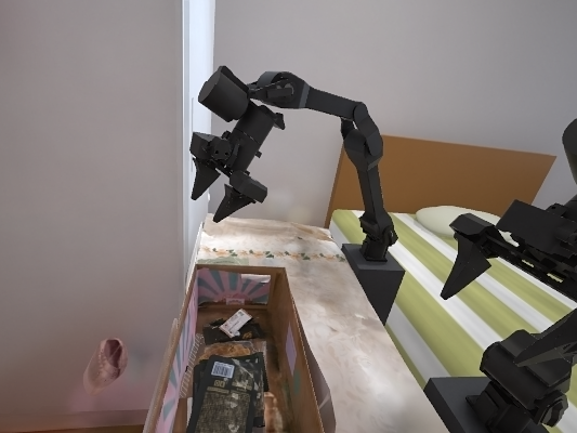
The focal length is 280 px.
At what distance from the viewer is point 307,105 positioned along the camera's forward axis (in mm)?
516

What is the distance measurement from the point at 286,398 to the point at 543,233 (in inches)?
14.80

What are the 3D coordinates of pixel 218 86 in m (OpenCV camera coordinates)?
(-0.106, -0.195, 0.416)

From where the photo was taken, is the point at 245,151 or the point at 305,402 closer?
the point at 305,402

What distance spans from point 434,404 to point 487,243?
0.321m

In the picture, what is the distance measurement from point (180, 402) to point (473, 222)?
44.9 centimetres

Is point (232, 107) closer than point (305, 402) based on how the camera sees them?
No

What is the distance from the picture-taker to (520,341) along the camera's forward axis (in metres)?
0.407

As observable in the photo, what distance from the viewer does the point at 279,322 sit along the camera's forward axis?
1.791 feet

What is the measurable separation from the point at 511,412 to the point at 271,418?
13.35 inches

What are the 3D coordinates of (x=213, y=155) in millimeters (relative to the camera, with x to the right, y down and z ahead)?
(-116, -94, 427)

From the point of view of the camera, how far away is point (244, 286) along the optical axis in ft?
1.775

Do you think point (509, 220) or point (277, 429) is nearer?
point (509, 220)

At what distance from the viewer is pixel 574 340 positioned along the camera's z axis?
24.9cm

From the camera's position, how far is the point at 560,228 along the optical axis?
9.46 inches

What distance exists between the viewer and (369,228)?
2.599 ft

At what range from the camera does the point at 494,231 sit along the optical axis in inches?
13.40
